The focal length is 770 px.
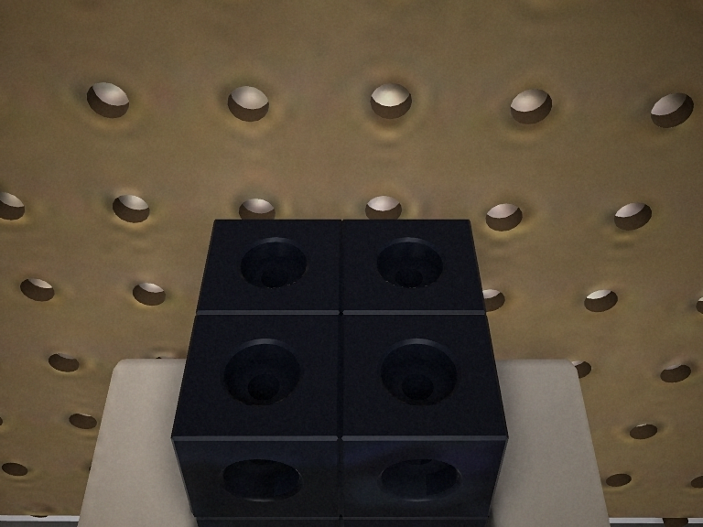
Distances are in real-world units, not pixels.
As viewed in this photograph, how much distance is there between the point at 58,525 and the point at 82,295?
104.2 cm

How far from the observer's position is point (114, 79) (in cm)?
13.4

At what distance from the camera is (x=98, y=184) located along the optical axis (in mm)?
151

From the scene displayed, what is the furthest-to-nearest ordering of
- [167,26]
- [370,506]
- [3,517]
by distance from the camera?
1. [3,517]
2. [167,26]
3. [370,506]

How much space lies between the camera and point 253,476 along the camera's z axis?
10.0 cm

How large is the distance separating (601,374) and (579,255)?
4.3 cm

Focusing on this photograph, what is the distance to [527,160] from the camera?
146 mm

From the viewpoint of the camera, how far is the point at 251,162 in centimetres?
14.7

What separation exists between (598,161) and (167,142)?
0.268 feet

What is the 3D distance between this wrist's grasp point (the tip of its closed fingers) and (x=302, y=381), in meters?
0.031

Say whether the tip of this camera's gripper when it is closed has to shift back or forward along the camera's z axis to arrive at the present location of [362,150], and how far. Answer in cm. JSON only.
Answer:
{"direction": "forward", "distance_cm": 2.0}

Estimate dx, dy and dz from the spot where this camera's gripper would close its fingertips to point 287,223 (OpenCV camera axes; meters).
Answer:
(-0.009, -0.029, -0.008)

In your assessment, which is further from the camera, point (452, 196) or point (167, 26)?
point (452, 196)

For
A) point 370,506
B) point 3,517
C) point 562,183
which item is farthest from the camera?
point 3,517

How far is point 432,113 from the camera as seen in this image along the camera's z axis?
0.456 ft

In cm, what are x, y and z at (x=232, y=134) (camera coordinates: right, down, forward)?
(-2.2, -2.4, 14.2)

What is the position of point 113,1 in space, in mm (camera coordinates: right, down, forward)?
(-39, -43, 124)

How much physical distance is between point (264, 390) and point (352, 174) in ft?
0.193

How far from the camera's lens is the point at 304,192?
15.2 centimetres

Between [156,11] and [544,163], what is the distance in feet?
0.247

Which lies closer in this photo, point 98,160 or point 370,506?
point 370,506

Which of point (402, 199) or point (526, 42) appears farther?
point (402, 199)

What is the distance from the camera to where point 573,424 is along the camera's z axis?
111 millimetres

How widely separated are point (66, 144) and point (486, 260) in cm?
8.8

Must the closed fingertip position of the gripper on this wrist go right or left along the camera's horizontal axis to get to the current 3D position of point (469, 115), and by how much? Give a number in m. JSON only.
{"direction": "right", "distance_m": 0.022}

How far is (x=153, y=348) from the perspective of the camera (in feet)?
0.609

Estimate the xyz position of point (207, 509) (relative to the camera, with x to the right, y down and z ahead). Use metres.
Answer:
(-0.019, 0.032, 0.100)
